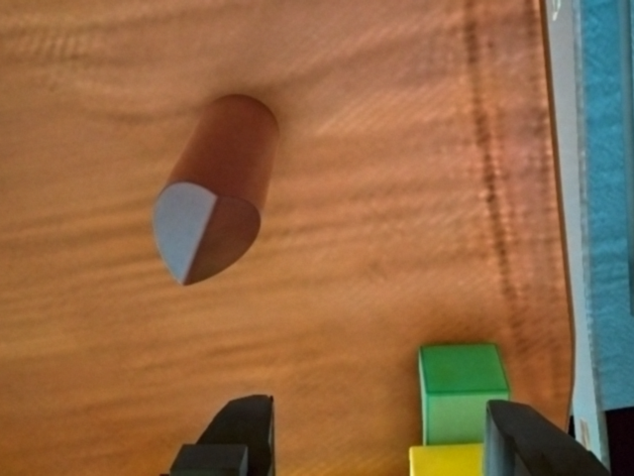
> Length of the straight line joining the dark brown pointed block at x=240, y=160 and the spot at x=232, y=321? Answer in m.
0.102 m.
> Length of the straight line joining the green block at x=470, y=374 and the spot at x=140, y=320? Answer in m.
0.124 m.
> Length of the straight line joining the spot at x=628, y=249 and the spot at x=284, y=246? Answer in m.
0.371 m.
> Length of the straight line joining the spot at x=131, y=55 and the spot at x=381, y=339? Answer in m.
0.136 m.
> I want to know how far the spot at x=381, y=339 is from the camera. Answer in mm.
292 mm.
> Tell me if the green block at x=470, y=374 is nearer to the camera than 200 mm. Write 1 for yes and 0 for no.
0
